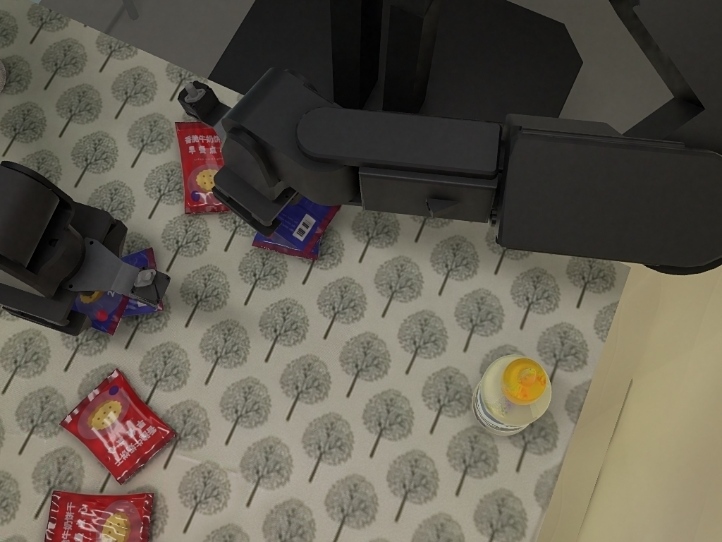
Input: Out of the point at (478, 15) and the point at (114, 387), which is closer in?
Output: The point at (114, 387).
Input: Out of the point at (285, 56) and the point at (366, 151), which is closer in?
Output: The point at (366, 151).
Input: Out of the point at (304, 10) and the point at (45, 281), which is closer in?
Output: The point at (45, 281).
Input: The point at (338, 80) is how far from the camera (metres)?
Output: ~1.35 m.
